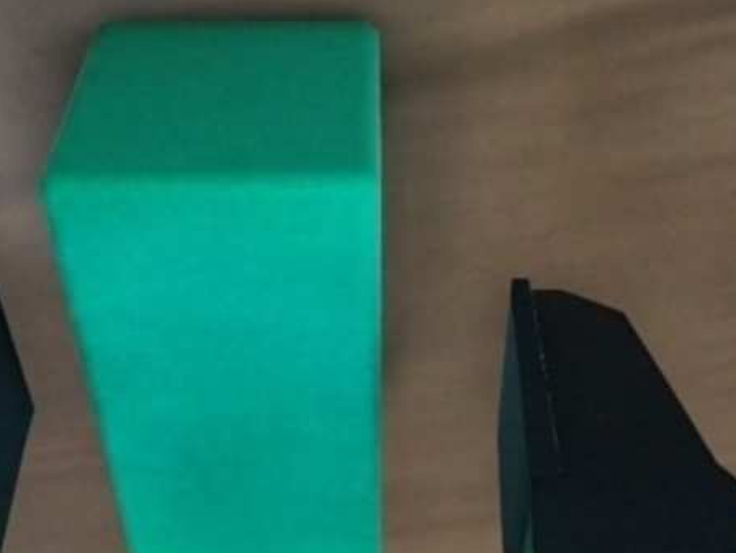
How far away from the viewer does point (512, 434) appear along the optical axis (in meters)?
0.106

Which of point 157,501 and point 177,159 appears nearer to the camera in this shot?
point 177,159

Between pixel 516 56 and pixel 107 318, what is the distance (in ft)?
0.170

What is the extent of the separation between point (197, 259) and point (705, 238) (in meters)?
0.068

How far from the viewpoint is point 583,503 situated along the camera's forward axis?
3.51 inches

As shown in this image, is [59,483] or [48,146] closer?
[48,146]

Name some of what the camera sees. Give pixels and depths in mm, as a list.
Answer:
- green block [206, 223]: 101 mm

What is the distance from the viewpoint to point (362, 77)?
0.110 meters

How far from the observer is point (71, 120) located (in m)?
0.105

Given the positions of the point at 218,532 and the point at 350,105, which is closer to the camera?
the point at 350,105

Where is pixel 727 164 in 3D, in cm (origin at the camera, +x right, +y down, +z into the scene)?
(4.2, -1.3, 13.3)

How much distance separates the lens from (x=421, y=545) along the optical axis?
183 mm

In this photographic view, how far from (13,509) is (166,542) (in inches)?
2.15

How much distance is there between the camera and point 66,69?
125mm

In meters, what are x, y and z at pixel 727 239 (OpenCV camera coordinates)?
(0.045, -0.005, 0.140)

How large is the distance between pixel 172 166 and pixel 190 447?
0.035 m

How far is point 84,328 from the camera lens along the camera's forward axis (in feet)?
0.359

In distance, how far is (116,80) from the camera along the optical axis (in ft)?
0.362
